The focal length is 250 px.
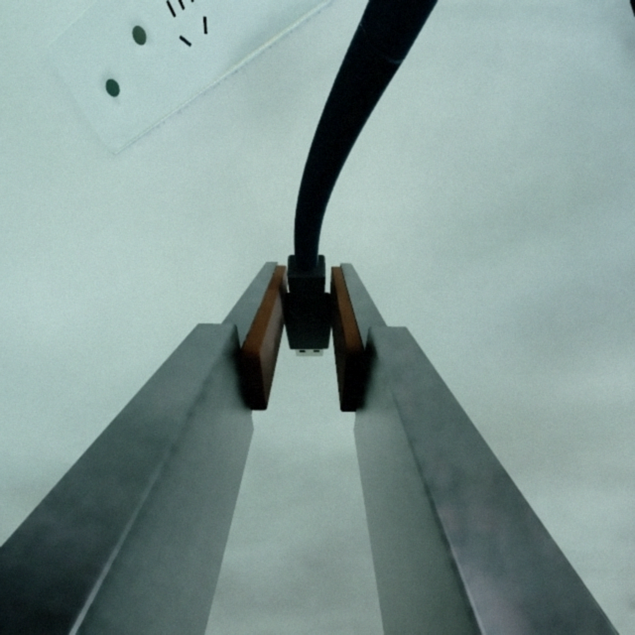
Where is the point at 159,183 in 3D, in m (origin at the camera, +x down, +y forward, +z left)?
(-0.093, 0.171, 0.109)

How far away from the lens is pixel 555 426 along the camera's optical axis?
21.3 centimetres

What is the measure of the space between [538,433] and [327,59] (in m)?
0.318

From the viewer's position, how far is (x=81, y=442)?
277 millimetres

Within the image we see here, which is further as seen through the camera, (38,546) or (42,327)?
(42,327)

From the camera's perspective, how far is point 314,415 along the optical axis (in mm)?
233

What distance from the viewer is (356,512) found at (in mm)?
278

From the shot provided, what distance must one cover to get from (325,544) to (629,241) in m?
0.404

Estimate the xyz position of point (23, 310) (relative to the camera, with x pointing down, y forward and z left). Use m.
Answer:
(-0.007, 0.220, 0.260)

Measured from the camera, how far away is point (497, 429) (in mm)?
219

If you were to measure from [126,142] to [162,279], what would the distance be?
91 mm

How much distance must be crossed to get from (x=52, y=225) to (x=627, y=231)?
39.8cm

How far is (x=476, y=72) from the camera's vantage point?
13.6cm

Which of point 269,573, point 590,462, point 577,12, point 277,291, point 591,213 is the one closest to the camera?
point 277,291

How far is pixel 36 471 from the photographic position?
30.5 cm

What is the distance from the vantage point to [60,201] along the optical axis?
0.182 meters

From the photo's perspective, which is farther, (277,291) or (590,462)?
(590,462)
